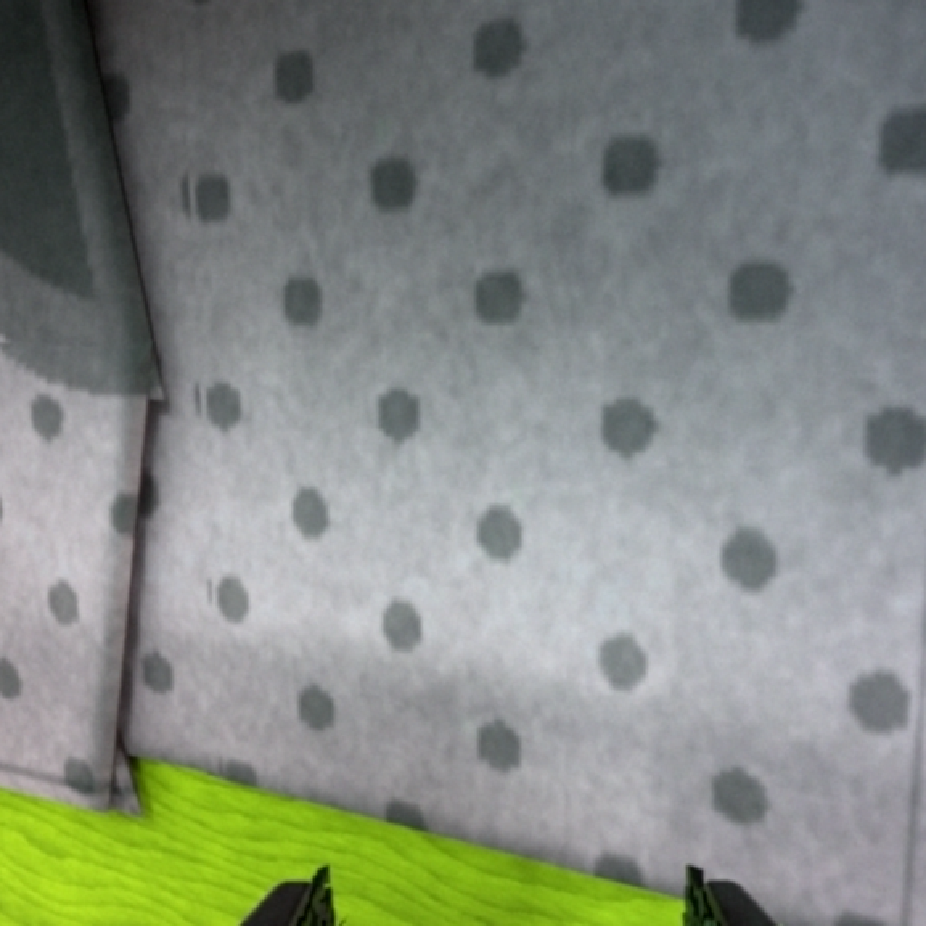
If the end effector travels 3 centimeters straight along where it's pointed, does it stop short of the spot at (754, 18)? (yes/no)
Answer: yes
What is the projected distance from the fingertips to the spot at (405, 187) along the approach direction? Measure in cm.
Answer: 7.9 centimeters
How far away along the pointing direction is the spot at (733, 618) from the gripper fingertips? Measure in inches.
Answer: 1.8 inches
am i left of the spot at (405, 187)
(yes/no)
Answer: no
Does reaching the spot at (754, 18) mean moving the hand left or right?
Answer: right
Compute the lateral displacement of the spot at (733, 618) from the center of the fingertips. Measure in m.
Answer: 0.033 meters right
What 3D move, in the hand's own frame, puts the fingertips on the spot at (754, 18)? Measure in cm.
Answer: 3.2 centimeters right, then 8.5 centimeters up, then 6.2 centimeters forward
